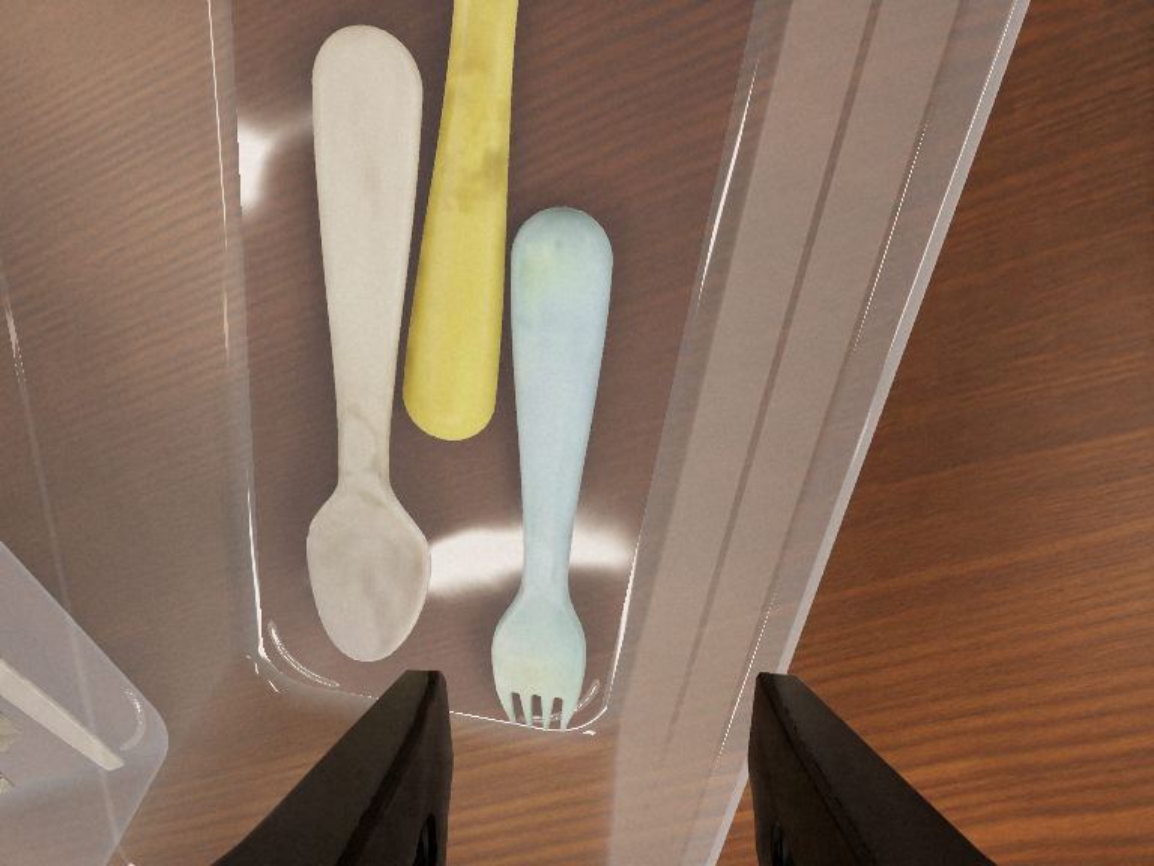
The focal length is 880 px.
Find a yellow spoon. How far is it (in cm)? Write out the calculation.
Location: (475, 271)
Edge pixels: (425, 215), (506, 222)
Size in the image = sqrt((506 - 425)**2 + (222 - 215)**2) = 81 px
True size ~ 1.7 cm
Distance = focal length * true size / size in the image = 880 * 1.7 / 81 = 18.5 cm
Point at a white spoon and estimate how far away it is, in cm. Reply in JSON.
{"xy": [383, 104], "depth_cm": 17.3}
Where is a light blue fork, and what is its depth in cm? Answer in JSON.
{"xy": [564, 397], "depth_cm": 20.2}
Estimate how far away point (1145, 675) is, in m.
0.24
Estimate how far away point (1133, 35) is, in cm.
16.5
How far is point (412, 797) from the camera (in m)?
0.07
